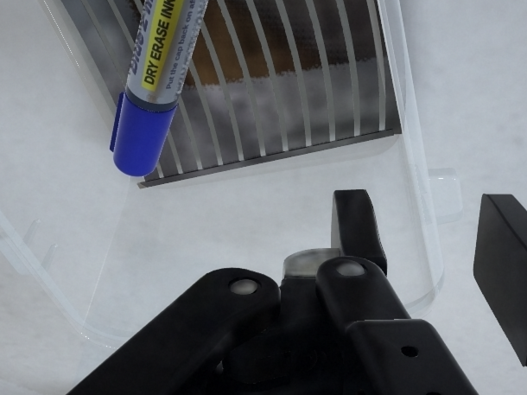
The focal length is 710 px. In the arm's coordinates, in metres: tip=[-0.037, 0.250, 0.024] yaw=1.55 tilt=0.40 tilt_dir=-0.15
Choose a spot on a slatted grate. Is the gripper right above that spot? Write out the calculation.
Slatted grate: pixel (293, 114)
Going straight down, the gripper lands at: (404, 139)
Error right in the image ≈ -0.030 m
Error up in the image ≈ -0.037 m, after correcting for the viewing angle (in raw pixels, the point is above the landing spot)
Image right, in the arm's axes = (cos(yaw), sin(yaw)) = (cos(1.55), sin(1.55)) = (0.021, 1.000)
Image up, in the arm's axes = (-sin(yaw), cos(yaw)) = (-1.000, 0.021)
Move = error right · image right + error up · image up = -0.030 · (0.021, 1.000) + (-0.037) · (-1.000, 0.021) = (0.036, -0.031) m
Goal = tip + move = (-0.037, 0.250) + (0.036, -0.031) = (-0.001, 0.219) m
Distance to move = √(0.036² + (-0.031)²) = 0.048 m
Lined up (within 0.02 m)? 0.048 ≥ 0.02, so no
